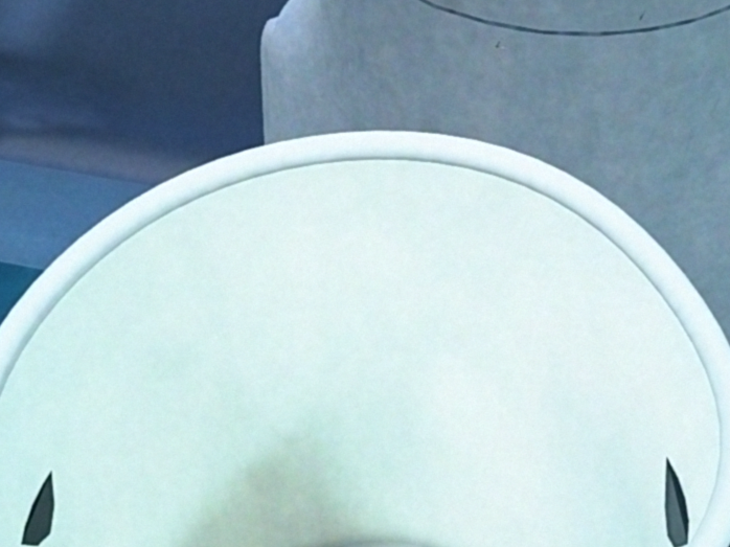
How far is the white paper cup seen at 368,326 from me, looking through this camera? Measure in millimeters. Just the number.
172

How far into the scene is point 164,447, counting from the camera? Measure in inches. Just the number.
6.7

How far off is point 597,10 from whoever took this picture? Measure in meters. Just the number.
0.257

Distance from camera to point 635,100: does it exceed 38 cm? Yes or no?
no

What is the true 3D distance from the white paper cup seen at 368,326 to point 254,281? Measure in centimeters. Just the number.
1.7

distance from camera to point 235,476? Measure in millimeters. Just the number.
184

